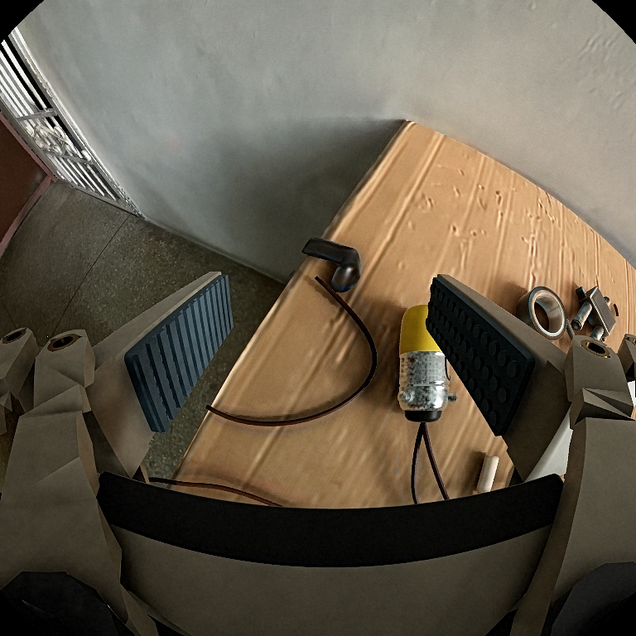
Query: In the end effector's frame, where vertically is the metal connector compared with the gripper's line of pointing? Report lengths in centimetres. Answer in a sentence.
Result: To line the gripper up with the metal connector in its own frame, it must move 3.0 cm down.
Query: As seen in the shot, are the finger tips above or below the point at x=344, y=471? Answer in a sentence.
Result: In the shot, the finger tips are above the point at x=344, y=471.
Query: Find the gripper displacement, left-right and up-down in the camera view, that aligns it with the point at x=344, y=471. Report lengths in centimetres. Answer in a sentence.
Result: Relative to where the gripper currently aims, the point at x=344, y=471 lies 1.1 cm to the right and 11.0 cm down.
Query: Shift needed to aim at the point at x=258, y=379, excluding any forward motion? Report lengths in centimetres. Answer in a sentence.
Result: Along its own axes, the gripper should go toward the point at x=258, y=379 by 4.1 cm to the left and 6.9 cm down.
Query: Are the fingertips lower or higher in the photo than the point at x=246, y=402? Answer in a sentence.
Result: The fingertips are higher in the photo.
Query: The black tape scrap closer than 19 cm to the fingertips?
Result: Yes.
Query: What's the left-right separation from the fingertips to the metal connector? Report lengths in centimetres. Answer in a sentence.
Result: The side-to-side move that centers the gripper on the metal connector is 23.9 cm to the right.
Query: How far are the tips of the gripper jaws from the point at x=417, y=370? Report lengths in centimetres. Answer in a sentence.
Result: The gap between the jaw tips and the point at x=417, y=370 is about 7.2 cm.
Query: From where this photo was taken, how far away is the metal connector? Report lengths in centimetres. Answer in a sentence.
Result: The metal connector appears at a camera distance of 16.0 cm.
